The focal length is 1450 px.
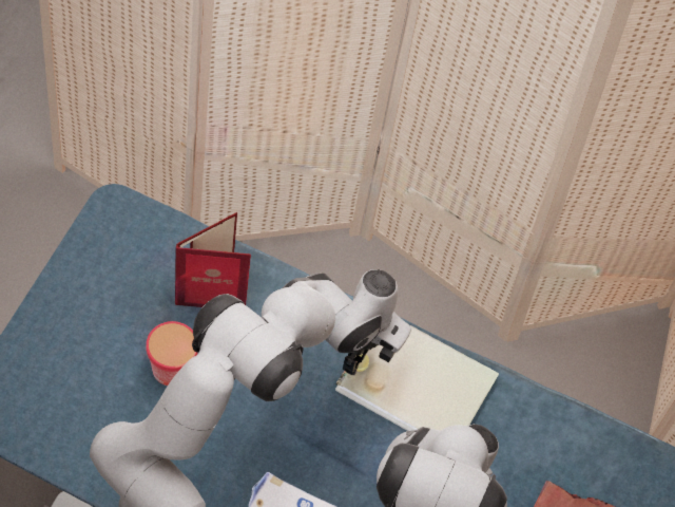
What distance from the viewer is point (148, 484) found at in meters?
2.608

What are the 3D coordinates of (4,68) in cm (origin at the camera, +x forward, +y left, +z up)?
(446.2, 102.7, 57.1)

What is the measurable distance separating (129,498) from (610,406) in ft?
6.051

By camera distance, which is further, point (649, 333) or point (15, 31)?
point (15, 31)

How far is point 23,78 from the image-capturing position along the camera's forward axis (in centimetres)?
444.9

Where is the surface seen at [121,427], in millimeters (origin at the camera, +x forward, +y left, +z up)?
(2658, 396, -319)

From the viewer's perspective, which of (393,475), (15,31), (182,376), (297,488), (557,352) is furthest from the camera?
(15,31)

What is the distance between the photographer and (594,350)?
4160 millimetres

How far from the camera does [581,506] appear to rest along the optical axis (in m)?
3.089

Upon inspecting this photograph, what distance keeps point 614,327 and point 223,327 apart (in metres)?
1.947

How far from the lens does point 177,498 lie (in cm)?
260.0

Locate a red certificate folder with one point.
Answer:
(211,244)

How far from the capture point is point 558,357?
162.80 inches

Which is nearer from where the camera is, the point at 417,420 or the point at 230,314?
the point at 230,314

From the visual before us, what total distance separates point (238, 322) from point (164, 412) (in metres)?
0.205

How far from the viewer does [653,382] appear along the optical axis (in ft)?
13.531

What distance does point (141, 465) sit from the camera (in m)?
2.620

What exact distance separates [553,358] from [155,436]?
1.833m
